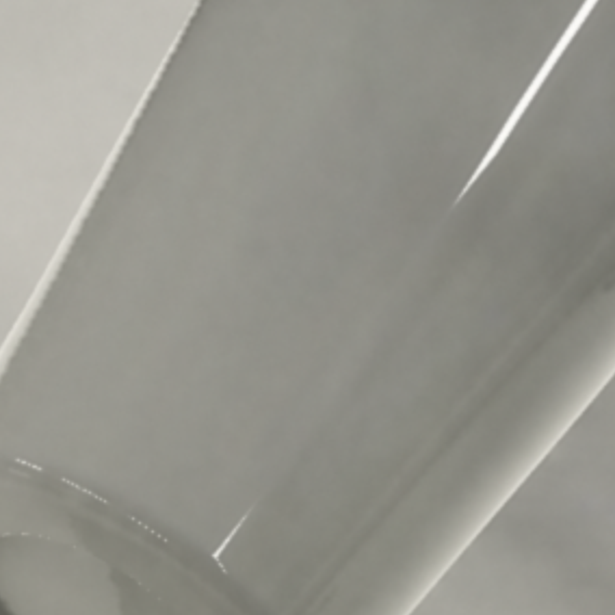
dist the white mug seen at (364, 315) to the surface at (161, 581) (cm) = 4.6
the white mug seen at (364, 315) distance to camera (cm) = 47.0
the surface at (221, 499) distance from the surface at (245, 109) (cm) = 6.1
the surface at (193, 406) z distance from camera (cm) = 46.0
direct distance the surface at (9, 434)–the surface at (187, 111) (cm) = 5.8
the surface at (161, 581) depth estimate (cm) = 45.6
point-to-point distance the surface at (1, 531)–the surface at (193, 406) (cm) = 3.3
